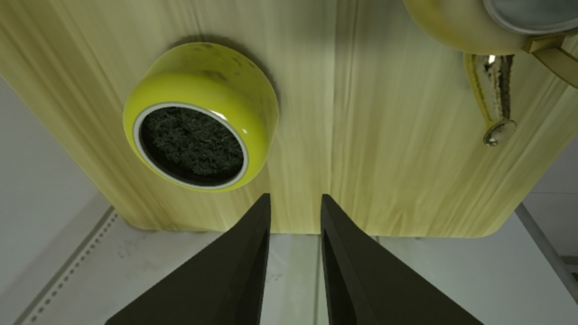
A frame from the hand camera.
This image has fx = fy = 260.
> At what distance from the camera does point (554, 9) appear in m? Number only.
0.138
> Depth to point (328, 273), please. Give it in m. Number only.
0.098
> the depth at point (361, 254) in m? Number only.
0.067
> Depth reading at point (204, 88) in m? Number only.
0.189
